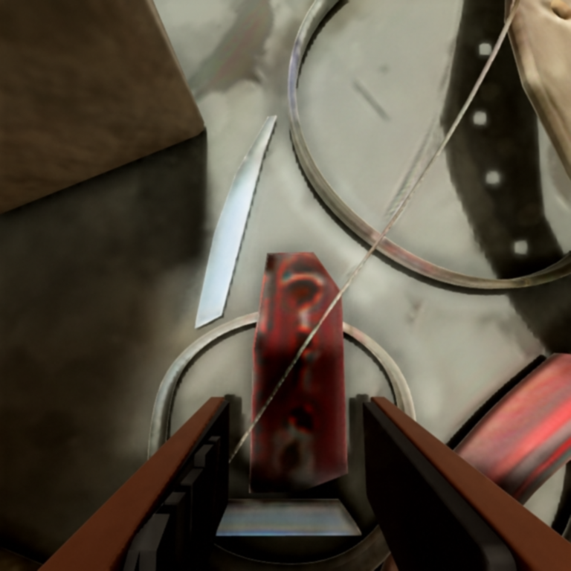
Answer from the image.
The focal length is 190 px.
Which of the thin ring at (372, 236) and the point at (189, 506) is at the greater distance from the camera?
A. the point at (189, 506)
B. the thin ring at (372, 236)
B.
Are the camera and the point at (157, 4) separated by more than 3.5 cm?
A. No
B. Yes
B.
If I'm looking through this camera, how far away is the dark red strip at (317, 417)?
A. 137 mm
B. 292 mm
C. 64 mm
C.
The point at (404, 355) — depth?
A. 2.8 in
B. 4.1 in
A.
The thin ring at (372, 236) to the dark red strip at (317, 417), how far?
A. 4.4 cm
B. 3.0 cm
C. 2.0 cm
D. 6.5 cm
D.
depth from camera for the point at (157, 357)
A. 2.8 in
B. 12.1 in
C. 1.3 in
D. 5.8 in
A.
